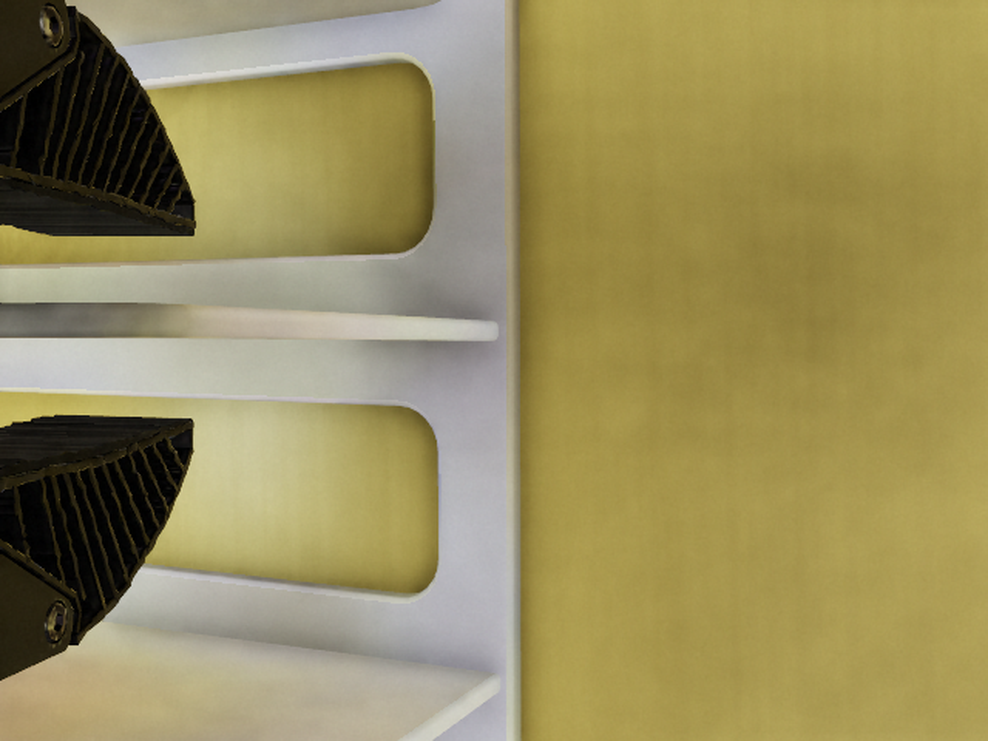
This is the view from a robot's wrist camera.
Sideways move to line up with the point at (908,20), please. Answer in cm.
right by 14.0 cm

Sideways move to line up with the point at (667,687), please. Answer in cm.
right by 9.2 cm

Sideways move to line up with the point at (443,37), please. Answer in cm.
right by 3.7 cm

